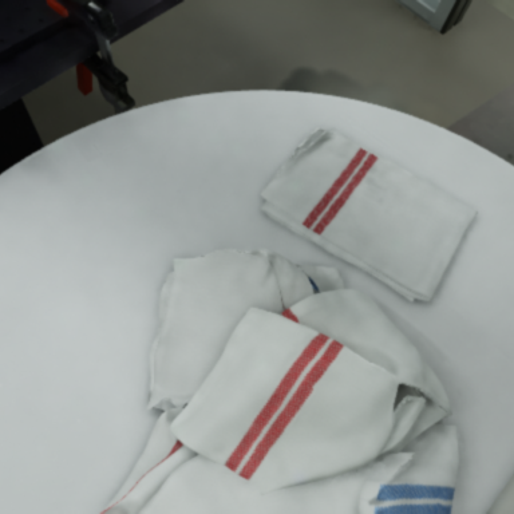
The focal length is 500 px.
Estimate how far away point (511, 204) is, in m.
0.62
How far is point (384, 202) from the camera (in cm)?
60.1
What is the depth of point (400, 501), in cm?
39.2
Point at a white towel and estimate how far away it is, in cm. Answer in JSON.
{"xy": [372, 217], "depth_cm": 59.1}
